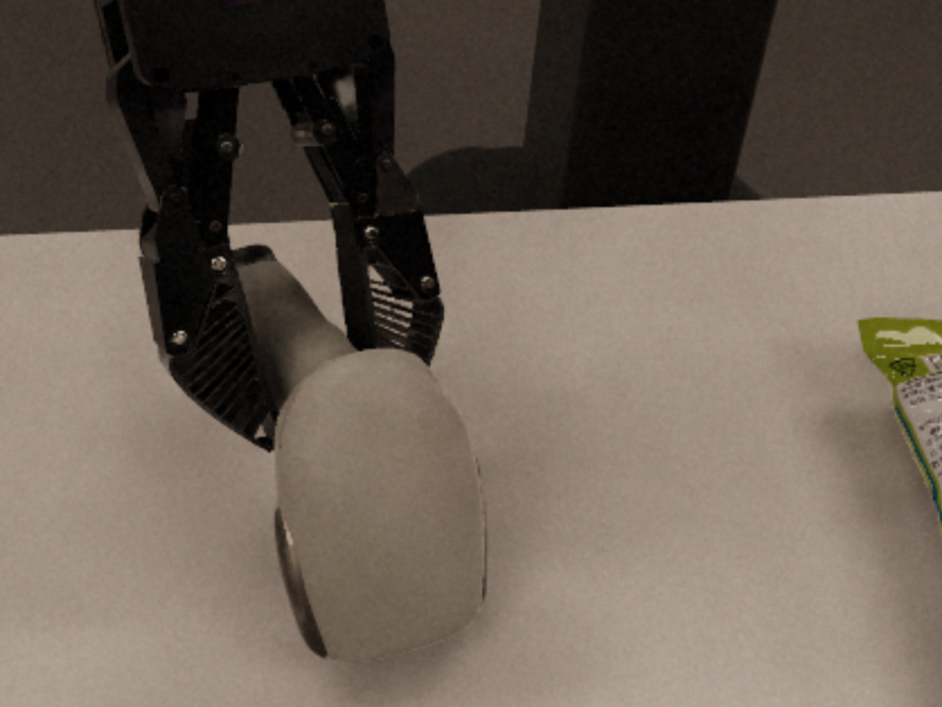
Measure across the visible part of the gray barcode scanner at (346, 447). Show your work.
Real size ~ 6.1 cm
Opposite edges: (275, 458), (466, 429)
Size in the image = sqrt((466 - 275)**2 + (458 - 429)**2) = 193 px
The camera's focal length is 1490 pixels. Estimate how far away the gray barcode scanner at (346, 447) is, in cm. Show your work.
Distance = focal length * real size / size in the image = 1490 * 6.1 / 193 = 47.1 cm
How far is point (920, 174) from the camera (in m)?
2.167
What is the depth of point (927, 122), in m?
2.276
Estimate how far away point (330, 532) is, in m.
0.459
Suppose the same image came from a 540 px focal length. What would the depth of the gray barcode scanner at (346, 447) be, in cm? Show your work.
Distance = focal length * real size / size in the image = 540 * 6.1 / 193 = 17.1 cm
